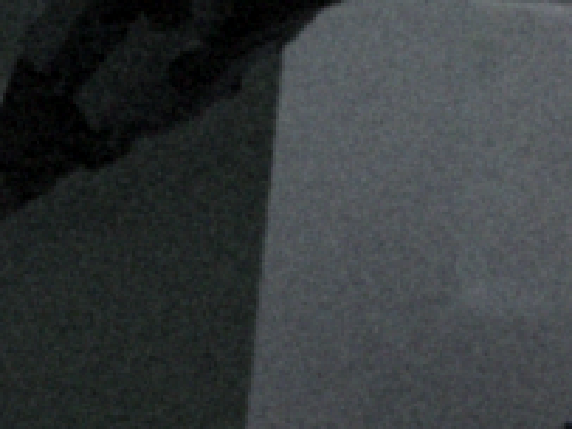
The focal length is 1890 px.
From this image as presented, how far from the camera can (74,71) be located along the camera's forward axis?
0.28 meters

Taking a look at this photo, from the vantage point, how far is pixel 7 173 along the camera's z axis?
0.31 m

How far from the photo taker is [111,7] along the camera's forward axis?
25.6 centimetres

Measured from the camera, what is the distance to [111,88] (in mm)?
253

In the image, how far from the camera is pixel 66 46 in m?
0.26

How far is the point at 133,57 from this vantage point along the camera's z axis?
9.65 inches

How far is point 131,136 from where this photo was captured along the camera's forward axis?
0.27 meters

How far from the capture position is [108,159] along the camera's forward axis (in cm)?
30.4

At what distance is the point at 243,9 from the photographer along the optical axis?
0.23 m
